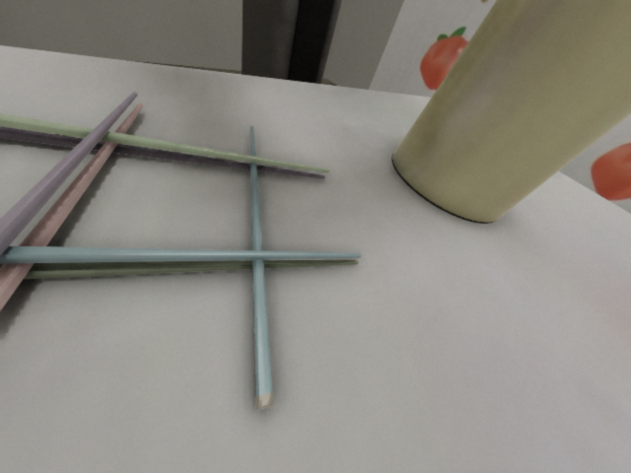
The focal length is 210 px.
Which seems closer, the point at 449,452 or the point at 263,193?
the point at 449,452

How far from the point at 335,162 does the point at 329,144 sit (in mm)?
40

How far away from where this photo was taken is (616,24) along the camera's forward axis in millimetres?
132

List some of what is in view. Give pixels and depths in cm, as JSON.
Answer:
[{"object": "pale green chopstick", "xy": [113, 137], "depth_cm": 14.9}, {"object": "light blue chopstick", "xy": [264, 367], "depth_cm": 9.2}, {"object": "pink chopstick", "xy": [98, 161], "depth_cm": 13.8}, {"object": "purple chopstick", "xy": [37, 200], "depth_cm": 9.8}]

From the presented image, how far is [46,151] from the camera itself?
145mm

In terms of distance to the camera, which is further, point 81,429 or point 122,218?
point 122,218

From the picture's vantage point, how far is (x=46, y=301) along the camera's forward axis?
95 mm

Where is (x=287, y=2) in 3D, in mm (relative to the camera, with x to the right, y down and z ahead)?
(-55, -457, 412)

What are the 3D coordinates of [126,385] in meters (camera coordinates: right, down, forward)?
(-0.076, 0.060, 0.085)

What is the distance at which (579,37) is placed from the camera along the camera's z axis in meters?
0.141

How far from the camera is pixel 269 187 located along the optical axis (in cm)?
18.6

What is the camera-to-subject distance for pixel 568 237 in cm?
29.2

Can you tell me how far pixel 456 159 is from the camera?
0.212m

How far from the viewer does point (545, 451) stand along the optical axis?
0.113m

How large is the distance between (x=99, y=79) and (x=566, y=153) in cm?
45.4

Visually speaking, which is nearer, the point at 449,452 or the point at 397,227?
the point at 449,452

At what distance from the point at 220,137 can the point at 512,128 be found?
0.870 ft

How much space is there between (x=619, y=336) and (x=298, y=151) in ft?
1.147
